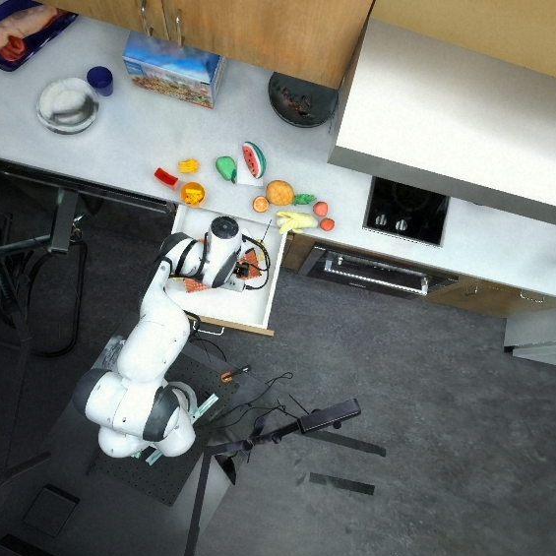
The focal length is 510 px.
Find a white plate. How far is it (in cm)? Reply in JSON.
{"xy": [71, 112], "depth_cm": 171.6}
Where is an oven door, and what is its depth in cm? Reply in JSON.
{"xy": [349, 275], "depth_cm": 213.3}
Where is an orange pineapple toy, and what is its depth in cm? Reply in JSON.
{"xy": [281, 194], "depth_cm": 174.6}
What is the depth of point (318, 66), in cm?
130.0
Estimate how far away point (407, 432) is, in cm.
267.3
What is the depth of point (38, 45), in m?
1.71
